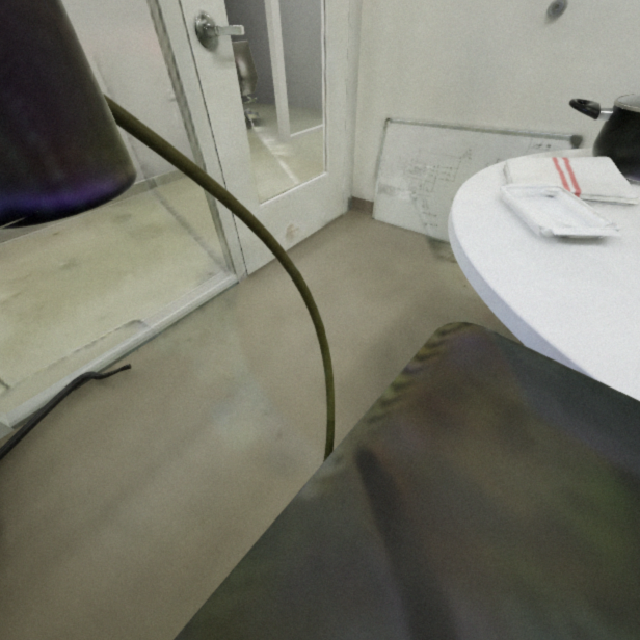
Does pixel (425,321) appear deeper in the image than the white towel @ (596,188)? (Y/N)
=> Y
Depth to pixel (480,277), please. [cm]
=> 36.2
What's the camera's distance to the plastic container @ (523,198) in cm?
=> 49.7
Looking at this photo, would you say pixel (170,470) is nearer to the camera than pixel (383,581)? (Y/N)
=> N
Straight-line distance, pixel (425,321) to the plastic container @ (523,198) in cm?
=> 83.9
